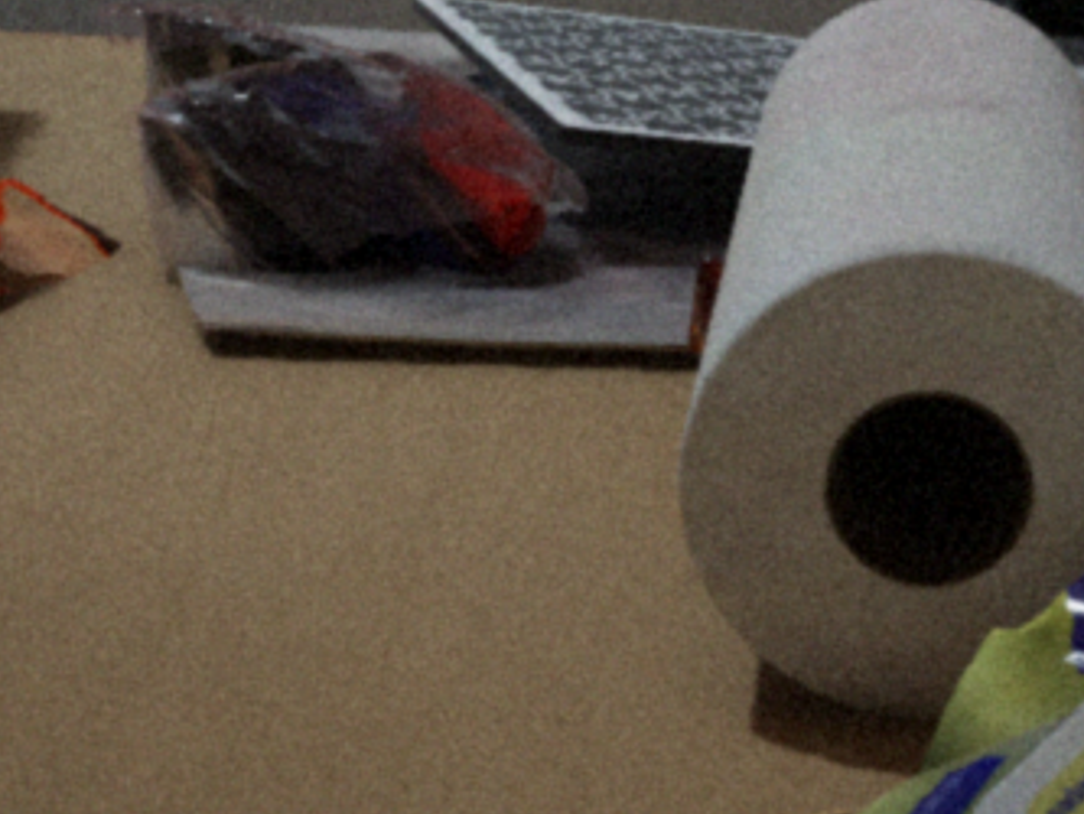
**Along its longest axis, how long is the clear plastic bag near [353, 128]?**
~128 mm.

**Estimate the distance from the camera to the clear plastic bag near [353, 128].**
~865 mm.

**Find the depth of the white paper towel roll near [965, 294].**
~572 mm.

**The clear plastic bag near [353, 128] to the white paper towel roll near [965, 294], how far?**
~344 mm.

